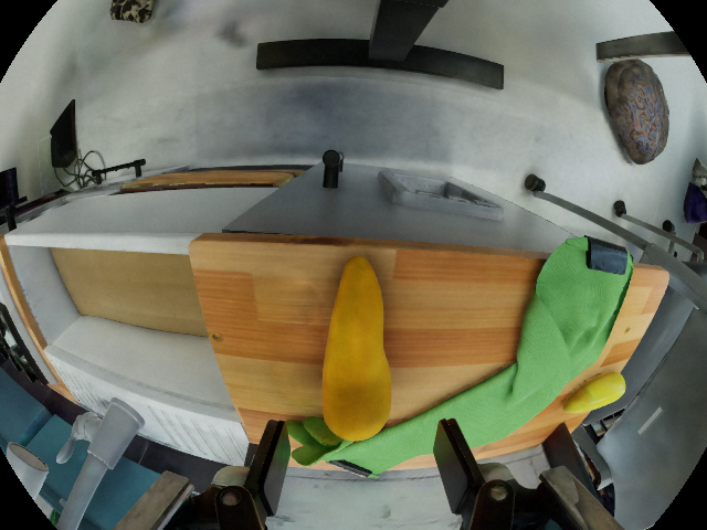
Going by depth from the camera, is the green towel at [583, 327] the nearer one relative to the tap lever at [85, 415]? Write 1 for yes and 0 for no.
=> 1
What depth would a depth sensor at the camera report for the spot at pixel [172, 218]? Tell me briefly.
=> Somewhere near 0.162 m.
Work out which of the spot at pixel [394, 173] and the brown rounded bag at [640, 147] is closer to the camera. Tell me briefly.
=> The spot at pixel [394, 173], I think.
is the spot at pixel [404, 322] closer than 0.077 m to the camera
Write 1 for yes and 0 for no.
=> 0
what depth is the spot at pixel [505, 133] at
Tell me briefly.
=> Roughly 0.595 m.
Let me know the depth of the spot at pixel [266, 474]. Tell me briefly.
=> The camera is 0.067 m from the spot at pixel [266, 474].
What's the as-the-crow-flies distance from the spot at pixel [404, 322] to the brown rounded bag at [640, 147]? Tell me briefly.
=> Somewhere around 1.063 m.
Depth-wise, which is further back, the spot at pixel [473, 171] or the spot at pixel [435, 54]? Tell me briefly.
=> The spot at pixel [473, 171].
